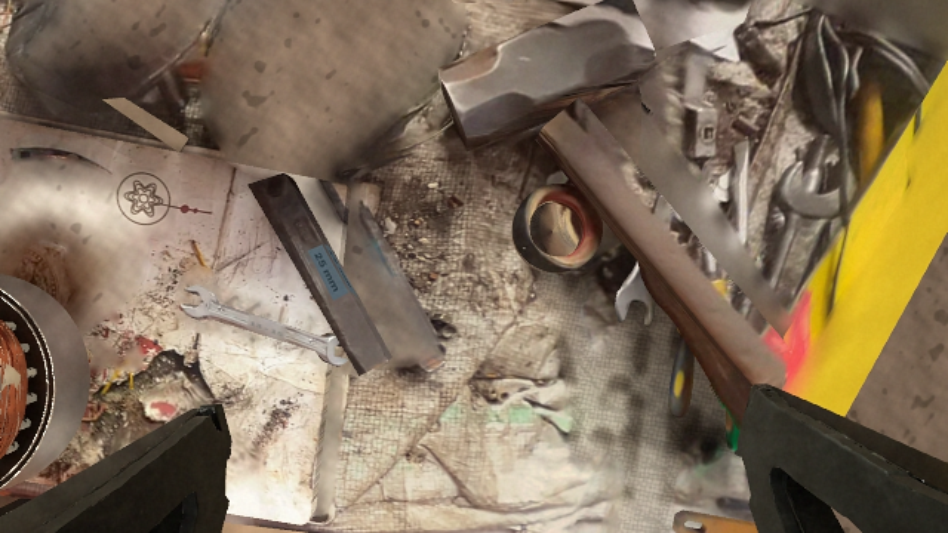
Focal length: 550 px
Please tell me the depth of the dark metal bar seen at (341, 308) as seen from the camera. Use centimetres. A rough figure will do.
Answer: 34 cm
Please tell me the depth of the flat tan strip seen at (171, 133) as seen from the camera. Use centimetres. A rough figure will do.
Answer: 38 cm
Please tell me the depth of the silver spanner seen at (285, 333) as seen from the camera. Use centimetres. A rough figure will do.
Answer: 36 cm
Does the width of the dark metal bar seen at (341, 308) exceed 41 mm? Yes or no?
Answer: no
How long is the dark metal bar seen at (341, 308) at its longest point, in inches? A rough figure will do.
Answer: 5 in
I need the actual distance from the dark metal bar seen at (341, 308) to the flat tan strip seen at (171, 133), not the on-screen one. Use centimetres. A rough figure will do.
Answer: 18 cm
